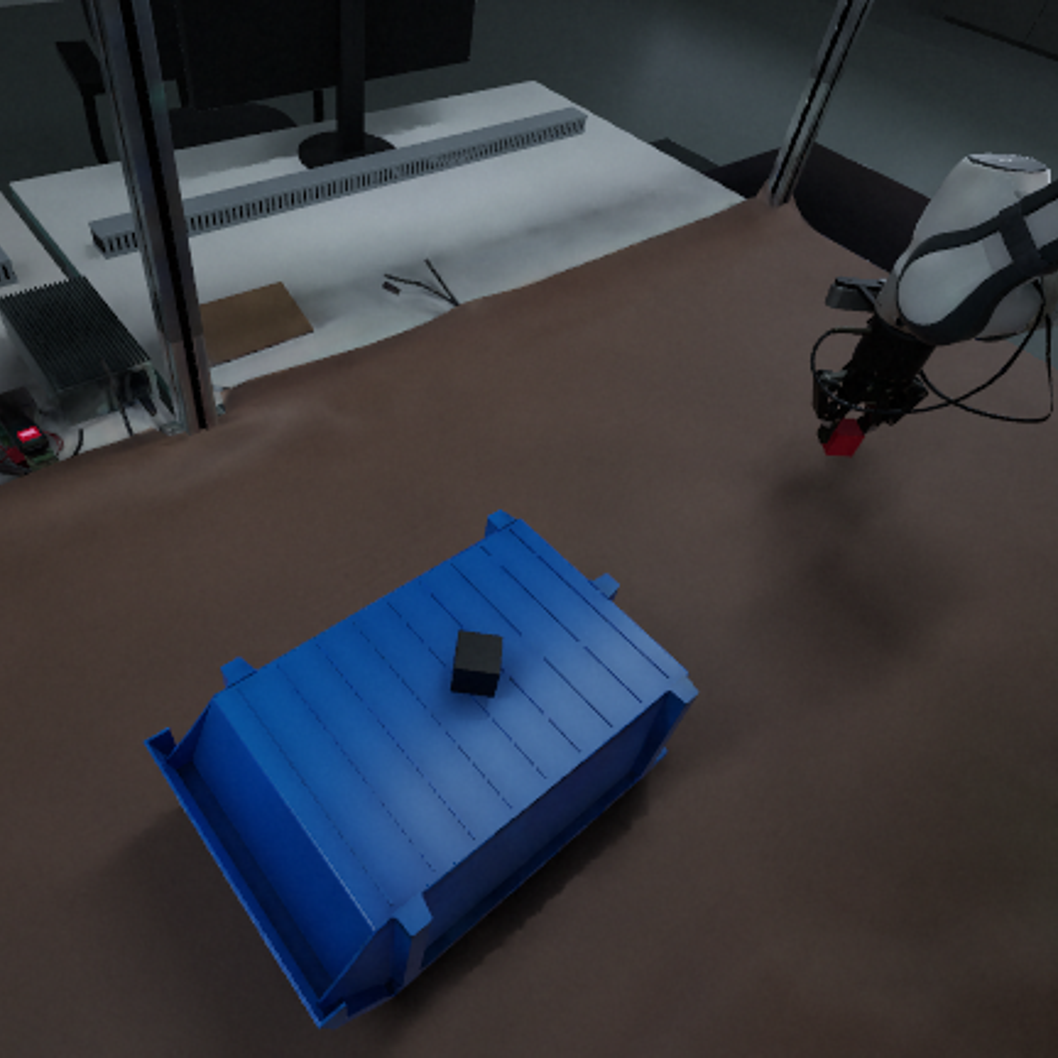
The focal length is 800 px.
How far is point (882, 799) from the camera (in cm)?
77.3
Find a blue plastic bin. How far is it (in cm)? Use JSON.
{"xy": [407, 841], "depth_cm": 55.0}
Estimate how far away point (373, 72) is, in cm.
150.8
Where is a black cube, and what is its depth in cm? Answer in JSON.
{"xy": [468, 674], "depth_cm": 60.5}
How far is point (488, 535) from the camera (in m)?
0.766
